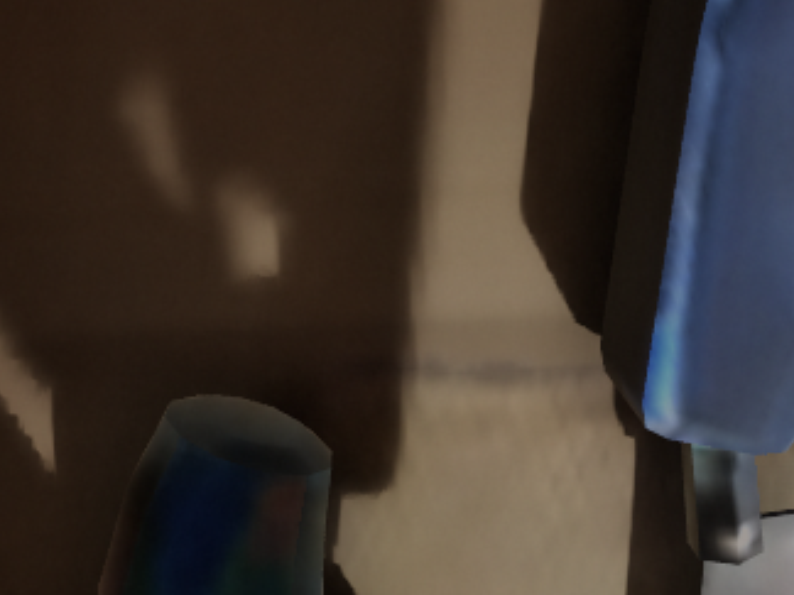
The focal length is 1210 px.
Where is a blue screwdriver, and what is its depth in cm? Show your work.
Position in the image: (199, 535)
Endpoints: (105, 562), (323, 567)
Size in pixels = sqrt((323 - 105)^2 + (567 - 562)^2) = 218 px
Real size: about 2.4 cm
Distance = focal length * real size / size in pixels = 1210 * 2.4 / 218 = 13.3 cm
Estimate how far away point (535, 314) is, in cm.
15.0
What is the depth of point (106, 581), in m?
0.133
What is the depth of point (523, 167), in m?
0.147
